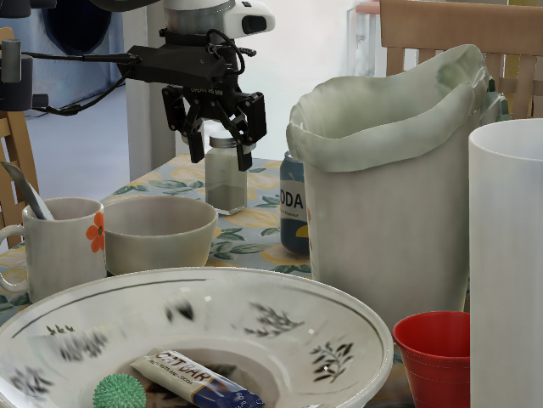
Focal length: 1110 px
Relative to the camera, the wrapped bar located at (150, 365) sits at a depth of 95.5 cm.
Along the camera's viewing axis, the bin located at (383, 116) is 119.8 cm out.
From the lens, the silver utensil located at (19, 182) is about 108.2 cm away.
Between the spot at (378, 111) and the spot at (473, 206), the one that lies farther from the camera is the spot at (378, 111).
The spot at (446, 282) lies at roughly 102.8 cm from the camera.
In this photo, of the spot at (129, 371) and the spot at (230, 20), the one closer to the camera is the spot at (129, 371).
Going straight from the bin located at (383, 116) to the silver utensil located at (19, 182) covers 39.1 cm.
